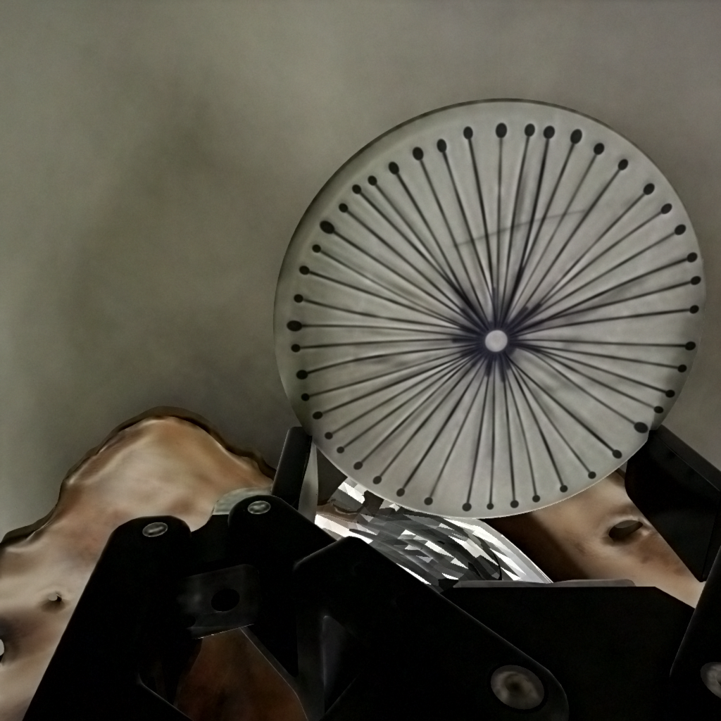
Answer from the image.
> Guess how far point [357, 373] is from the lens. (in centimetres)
approximately 14.0 cm
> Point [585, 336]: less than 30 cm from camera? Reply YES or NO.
YES
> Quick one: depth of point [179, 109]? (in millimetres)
approximately 208 mm
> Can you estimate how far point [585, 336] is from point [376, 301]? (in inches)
approximately 2.0 in
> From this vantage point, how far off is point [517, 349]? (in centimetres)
approximately 13.8 cm
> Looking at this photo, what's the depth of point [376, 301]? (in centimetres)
approximately 13.4 cm
